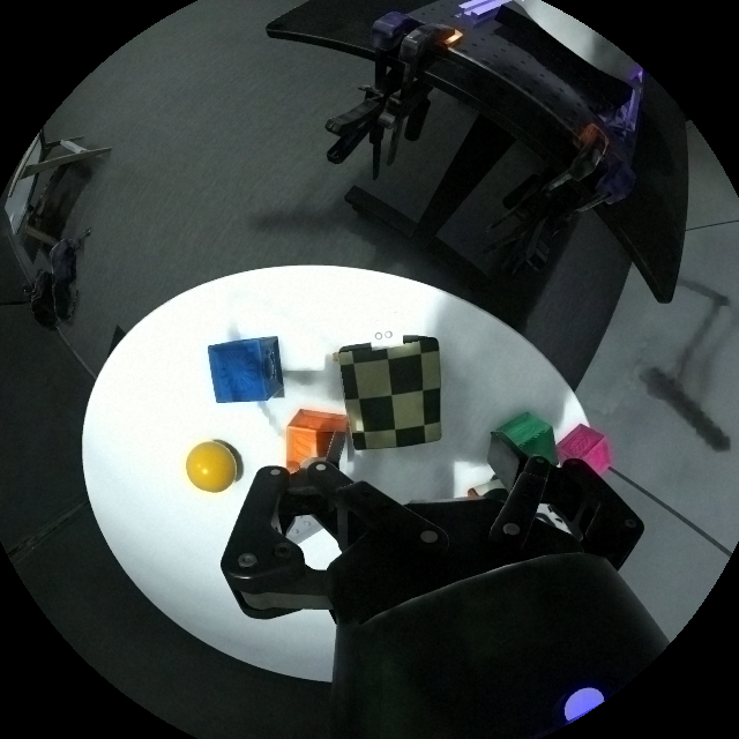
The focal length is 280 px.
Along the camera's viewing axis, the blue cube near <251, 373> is 9in out.
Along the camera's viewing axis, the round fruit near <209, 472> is 10in out.
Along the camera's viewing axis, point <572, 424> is 12in out.
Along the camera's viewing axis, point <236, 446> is 12in out.
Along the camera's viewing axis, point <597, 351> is 40in out.
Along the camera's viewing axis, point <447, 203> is 20in out.
